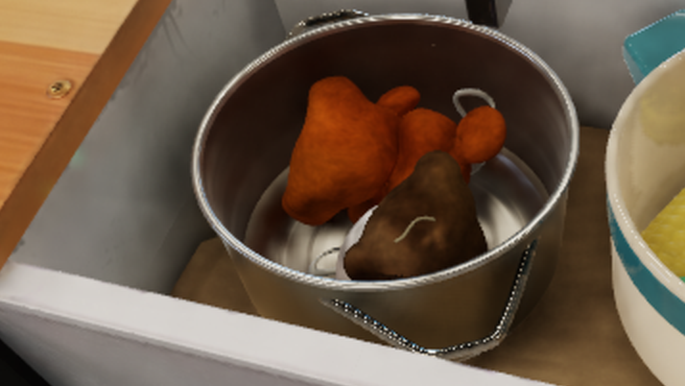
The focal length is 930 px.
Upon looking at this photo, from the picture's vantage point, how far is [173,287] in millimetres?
336

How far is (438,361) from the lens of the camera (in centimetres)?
21.0

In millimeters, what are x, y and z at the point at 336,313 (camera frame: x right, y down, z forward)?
(-2, 35, 270)

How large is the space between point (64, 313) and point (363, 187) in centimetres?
11.4

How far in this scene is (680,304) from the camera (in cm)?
22.6

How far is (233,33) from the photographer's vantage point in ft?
1.135

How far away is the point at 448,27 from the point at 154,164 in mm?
110

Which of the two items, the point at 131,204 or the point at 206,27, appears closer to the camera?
the point at 131,204

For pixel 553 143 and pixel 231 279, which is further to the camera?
pixel 231 279

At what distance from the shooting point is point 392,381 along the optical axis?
0.689 feet

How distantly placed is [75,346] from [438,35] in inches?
6.35

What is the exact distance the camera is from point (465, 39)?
327 mm

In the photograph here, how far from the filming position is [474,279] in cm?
26.1

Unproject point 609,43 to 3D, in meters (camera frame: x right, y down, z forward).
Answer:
(0.093, -0.052, 0.323)

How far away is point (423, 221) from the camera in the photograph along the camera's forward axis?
260 mm

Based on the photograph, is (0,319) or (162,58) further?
(162,58)

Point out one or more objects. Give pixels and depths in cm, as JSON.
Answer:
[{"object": "small orange plush toy", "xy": [329, 146], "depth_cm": 31.4}]

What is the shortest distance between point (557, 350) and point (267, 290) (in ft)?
0.308
